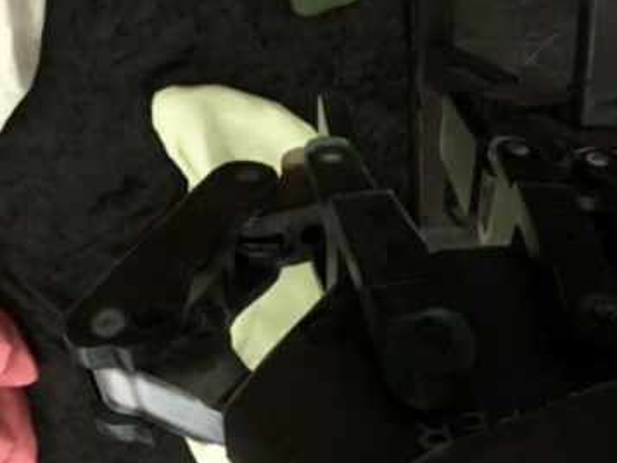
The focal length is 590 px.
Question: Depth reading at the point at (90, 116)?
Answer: 27.6 centimetres

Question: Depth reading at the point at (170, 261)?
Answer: 9.9 centimetres

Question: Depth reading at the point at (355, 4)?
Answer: 26.4 centimetres

